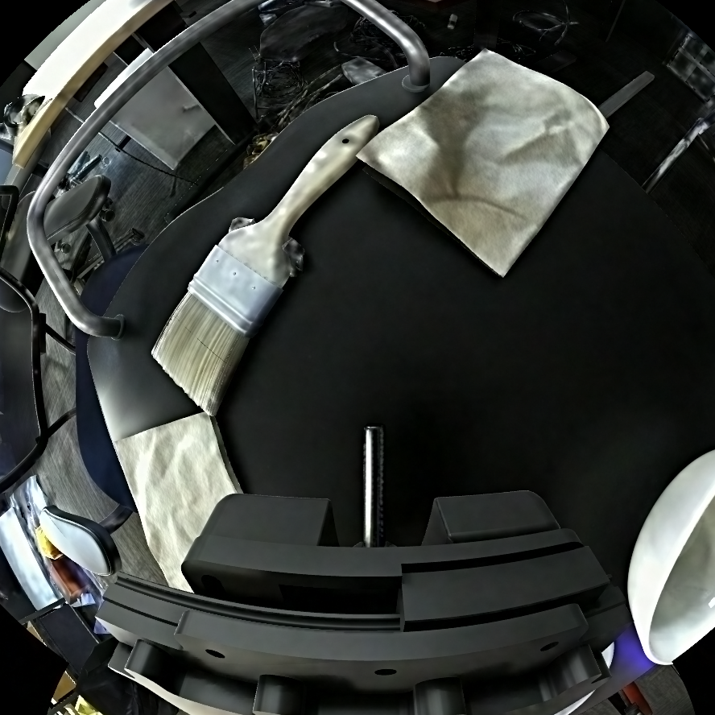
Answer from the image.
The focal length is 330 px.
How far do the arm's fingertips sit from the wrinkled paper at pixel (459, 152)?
About 21.9 centimeters
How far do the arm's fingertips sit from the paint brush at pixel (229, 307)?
About 14.7 centimeters
